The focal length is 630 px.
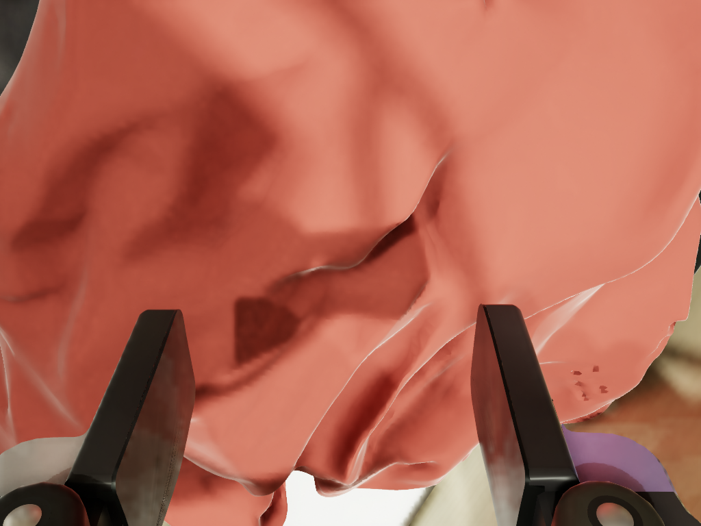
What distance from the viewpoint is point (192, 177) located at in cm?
13.3

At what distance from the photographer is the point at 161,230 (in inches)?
5.50

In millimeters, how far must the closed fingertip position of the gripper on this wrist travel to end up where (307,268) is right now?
25

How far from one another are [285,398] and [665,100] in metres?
0.12

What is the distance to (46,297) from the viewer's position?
0.545 ft

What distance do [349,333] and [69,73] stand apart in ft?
0.30

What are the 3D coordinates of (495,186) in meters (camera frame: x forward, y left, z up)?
(0.152, -0.035, 0.018)

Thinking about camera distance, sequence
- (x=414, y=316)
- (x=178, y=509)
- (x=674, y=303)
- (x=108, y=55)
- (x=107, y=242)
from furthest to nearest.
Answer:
(x=178, y=509) → (x=674, y=303) → (x=414, y=316) → (x=107, y=242) → (x=108, y=55)

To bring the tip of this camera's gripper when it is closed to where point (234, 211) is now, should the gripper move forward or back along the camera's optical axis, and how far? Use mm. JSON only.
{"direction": "forward", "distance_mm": 29}

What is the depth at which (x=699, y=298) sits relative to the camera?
0.898 ft

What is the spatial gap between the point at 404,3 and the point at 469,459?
27.6 centimetres

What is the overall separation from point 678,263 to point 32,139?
199mm

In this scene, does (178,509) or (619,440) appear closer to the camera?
(619,440)

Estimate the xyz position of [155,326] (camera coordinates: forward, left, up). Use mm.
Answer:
(103, 32, -10)

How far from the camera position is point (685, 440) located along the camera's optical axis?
0.25 metres

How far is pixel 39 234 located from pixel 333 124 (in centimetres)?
7.3

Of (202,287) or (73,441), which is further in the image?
(202,287)

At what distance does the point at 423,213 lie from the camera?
16.3 centimetres

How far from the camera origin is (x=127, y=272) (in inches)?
5.79

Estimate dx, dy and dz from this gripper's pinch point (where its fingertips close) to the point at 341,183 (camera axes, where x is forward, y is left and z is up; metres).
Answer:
(0.016, -0.001, 0.030)

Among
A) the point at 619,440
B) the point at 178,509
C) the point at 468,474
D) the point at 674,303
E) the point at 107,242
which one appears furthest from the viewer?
the point at 468,474

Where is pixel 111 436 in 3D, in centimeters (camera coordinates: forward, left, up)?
(8.3, 3.2, -2.3)

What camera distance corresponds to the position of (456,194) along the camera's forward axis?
0.15m

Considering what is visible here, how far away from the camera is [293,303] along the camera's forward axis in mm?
153

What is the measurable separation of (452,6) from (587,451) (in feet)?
0.26

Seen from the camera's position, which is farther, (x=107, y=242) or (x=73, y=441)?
(x=107, y=242)

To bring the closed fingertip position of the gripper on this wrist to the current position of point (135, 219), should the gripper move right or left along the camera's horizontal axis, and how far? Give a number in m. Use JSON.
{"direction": "left", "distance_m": 0.043}
